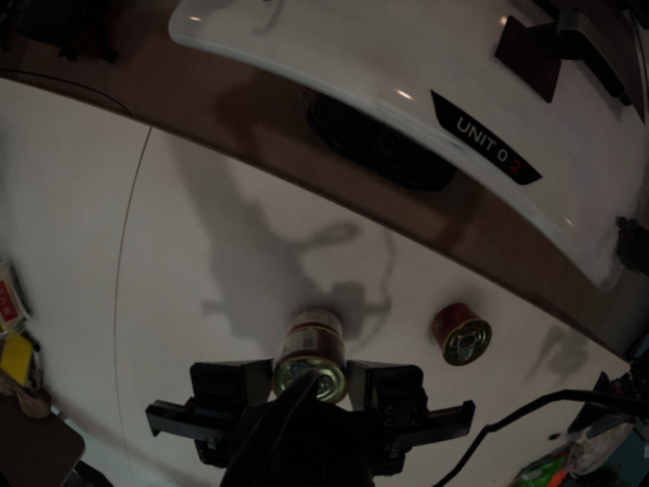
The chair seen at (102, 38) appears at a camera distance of 65 cm.
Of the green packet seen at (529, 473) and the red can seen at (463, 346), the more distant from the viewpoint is the green packet.
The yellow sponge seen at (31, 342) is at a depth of 28 cm.
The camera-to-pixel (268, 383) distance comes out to 17 cm.
